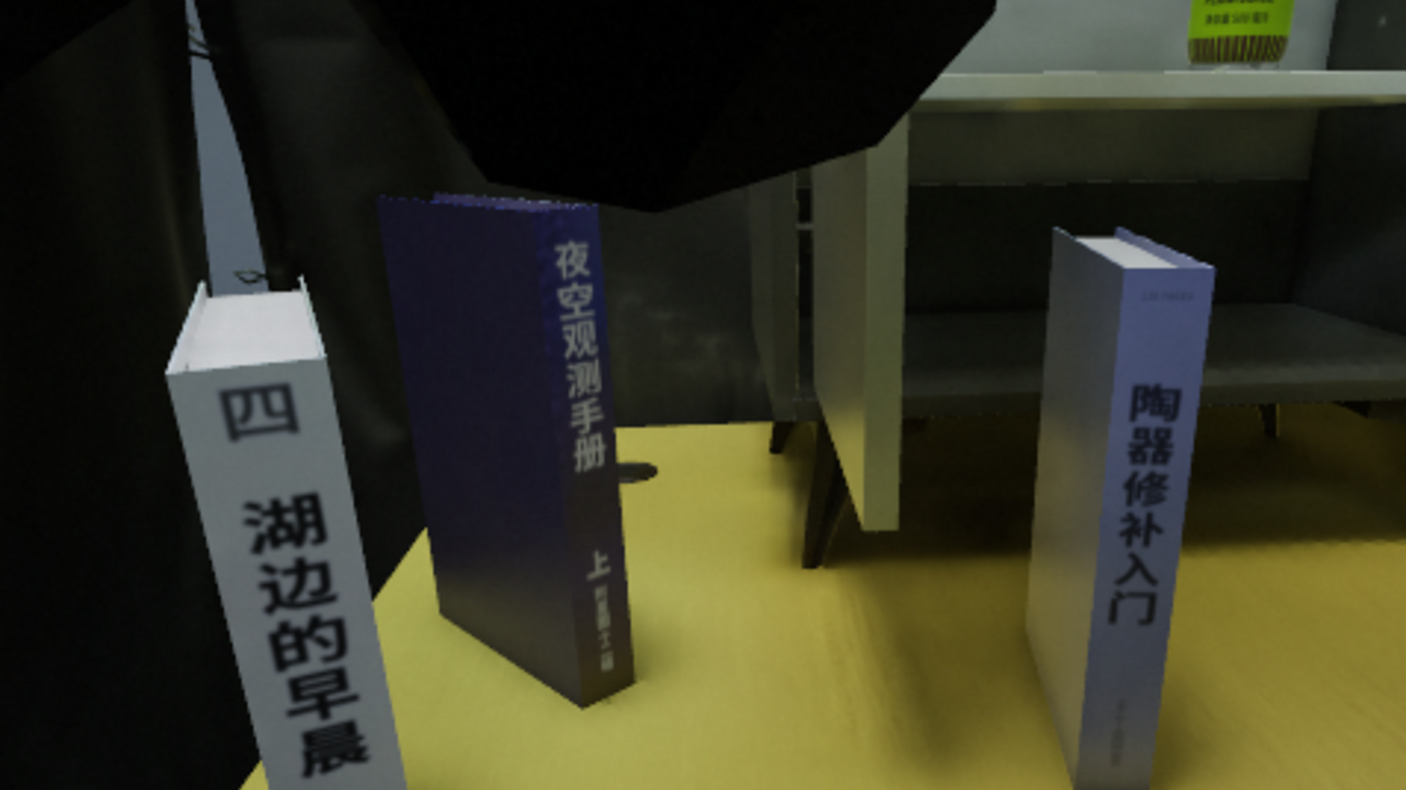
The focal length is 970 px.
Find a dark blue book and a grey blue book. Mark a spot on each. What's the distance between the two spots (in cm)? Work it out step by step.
Dark blue book: at (552, 582), depth ≈ 52.3 cm
Grey blue book: at (1106, 437), depth ≈ 40.8 cm
Difference across the image ≈ 27.2 cm
Depth difference = 52.3 − 40.8 = 11.5 cm
Total distance = √(difference across the image² + depth difference²) = √(27.2² + 11.5²) = 29.5 cm
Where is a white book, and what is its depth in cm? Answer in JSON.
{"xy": [269, 449], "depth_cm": 24.8}
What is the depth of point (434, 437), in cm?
57.9
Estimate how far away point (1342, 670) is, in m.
0.57
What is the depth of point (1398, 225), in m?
0.81
